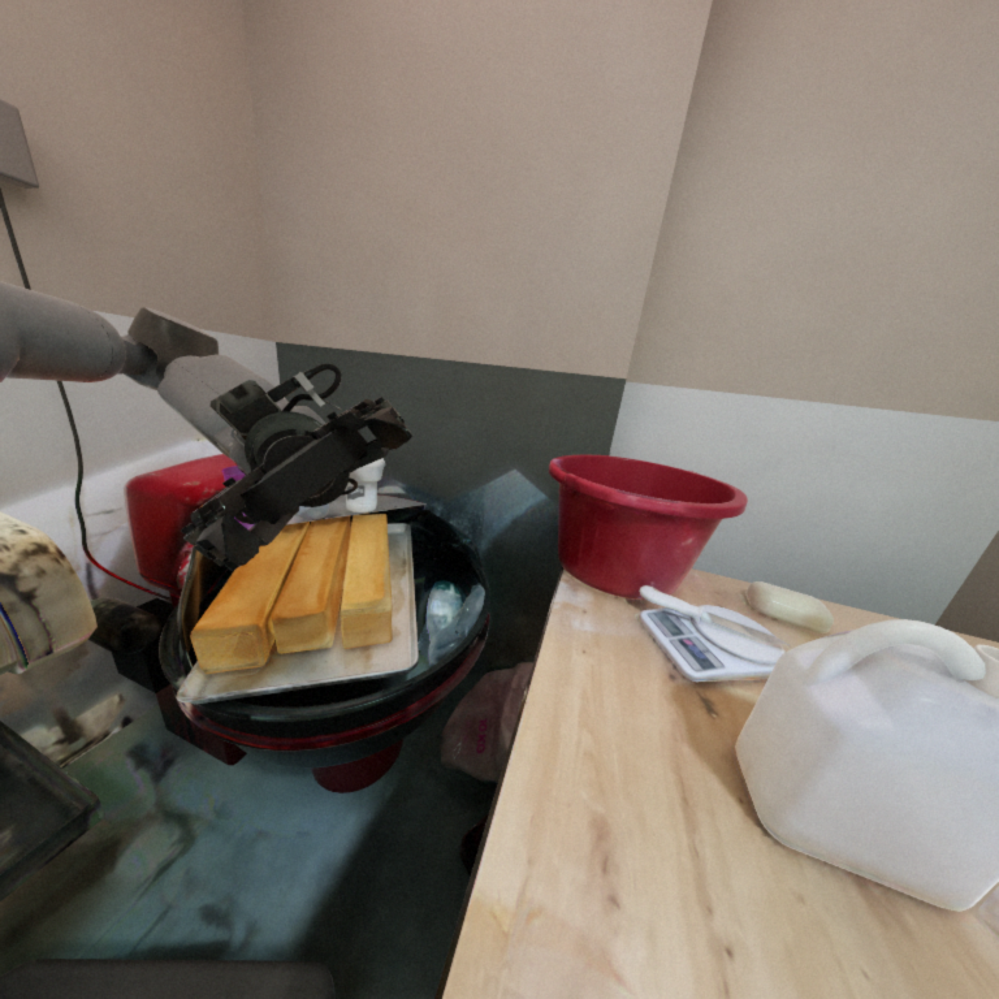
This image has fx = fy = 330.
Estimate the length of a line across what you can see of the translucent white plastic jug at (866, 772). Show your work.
True size ≈ 24.4 cm
Endpoints: (866, 626), (866, 878)
Size in the image = 878 − 626 = 252 px
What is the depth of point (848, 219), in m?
0.894
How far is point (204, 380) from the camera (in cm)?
40.3
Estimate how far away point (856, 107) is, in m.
0.836
